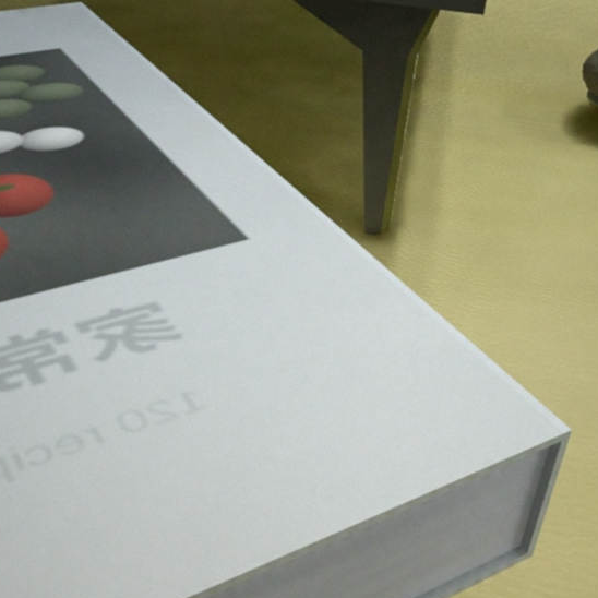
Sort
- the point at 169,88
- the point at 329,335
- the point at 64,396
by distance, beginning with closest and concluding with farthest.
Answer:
the point at 64,396 → the point at 329,335 → the point at 169,88

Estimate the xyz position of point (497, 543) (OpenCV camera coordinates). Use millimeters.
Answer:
(41, 51, 197)

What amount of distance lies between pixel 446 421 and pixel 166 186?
0.354 feet

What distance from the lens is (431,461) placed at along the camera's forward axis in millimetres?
173

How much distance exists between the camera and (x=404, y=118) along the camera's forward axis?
439 millimetres

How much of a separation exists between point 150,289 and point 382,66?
9.89 inches

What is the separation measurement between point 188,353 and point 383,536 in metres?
0.055

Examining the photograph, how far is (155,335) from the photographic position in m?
0.198

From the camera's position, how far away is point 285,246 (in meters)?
0.230

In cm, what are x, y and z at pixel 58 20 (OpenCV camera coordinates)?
(-8.8, -10.2, 34.6)

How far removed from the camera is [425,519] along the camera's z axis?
6.93 inches

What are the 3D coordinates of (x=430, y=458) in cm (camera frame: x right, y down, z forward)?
(2.4, 2.9, 17.3)

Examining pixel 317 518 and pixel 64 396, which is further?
pixel 64 396

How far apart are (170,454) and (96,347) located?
3.5cm

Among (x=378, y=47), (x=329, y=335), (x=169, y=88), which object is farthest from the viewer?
(x=378, y=47)

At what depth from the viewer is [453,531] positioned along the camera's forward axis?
184mm

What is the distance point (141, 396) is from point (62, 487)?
1.03 inches

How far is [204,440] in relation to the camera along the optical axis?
17.4 cm

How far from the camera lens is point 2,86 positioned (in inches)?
11.63

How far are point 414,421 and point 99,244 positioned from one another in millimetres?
90

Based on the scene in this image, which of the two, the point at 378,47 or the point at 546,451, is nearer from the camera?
the point at 546,451

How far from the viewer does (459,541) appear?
188 millimetres
